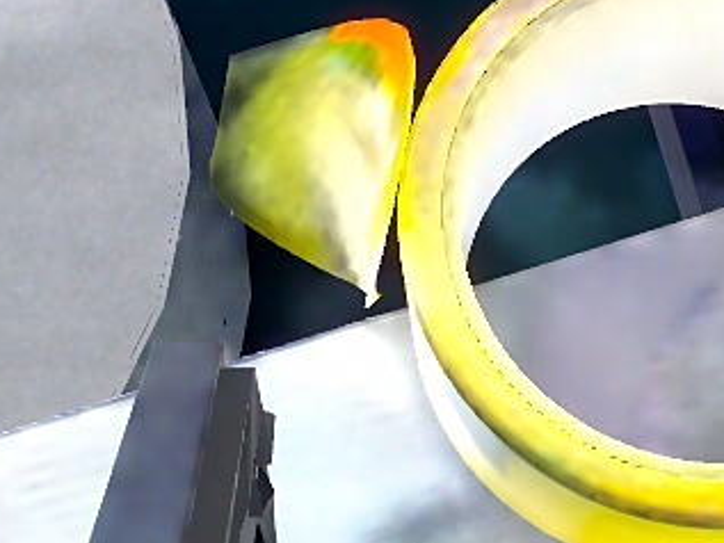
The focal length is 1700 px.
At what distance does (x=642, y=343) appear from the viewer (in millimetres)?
291

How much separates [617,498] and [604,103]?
91 mm

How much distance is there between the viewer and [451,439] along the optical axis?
0.937 ft

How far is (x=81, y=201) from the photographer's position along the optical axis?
0.800 meters

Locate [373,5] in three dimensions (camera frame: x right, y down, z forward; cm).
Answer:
(0.8, -17.6, 112.0)

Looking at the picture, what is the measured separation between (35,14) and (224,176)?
0.554 metres

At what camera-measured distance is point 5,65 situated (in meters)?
0.822

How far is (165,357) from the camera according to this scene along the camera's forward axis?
0.098m

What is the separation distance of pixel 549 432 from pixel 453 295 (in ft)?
0.079

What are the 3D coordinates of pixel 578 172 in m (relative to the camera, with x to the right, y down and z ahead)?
(0.139, -0.064, 1.079)

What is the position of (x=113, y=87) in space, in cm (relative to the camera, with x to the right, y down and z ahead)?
(-11.8, -8.8, 81.5)

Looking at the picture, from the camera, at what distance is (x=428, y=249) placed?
245 mm

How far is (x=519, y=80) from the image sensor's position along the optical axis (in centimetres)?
26.3

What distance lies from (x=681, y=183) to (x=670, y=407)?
2.419 feet

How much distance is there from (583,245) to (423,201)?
2.719 feet

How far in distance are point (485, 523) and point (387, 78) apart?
0.078 meters

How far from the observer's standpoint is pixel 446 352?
0.787ft

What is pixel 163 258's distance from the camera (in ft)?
2.591
